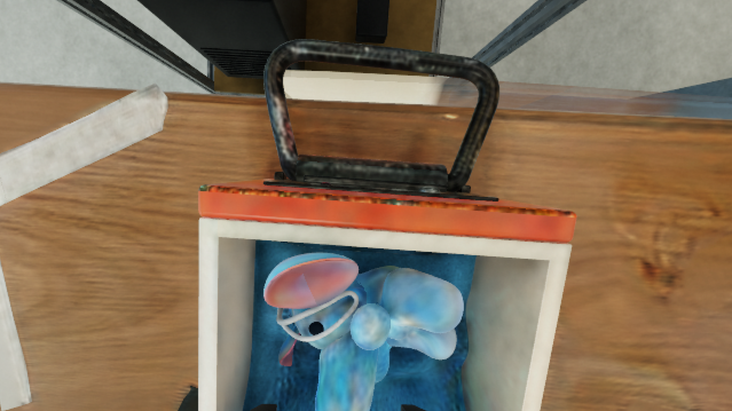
**Question:** depth of the small blue plush elephant near (348, 307)
[metres] Number only.
**Answer:** 0.102

**Question:** depth of the drawer near (511, 401)
[metres] Number only.
**Answer:** 0.106

**Question:** depth of the point at (687, 196)
[metres] Number only.
**Answer:** 0.190

**Question:** depth of the point at (529, 250)
[metres] Number only.
**Answer:** 0.094

**Question:** depth of the point at (383, 22)
[metres] Number only.
**Answer:** 0.594

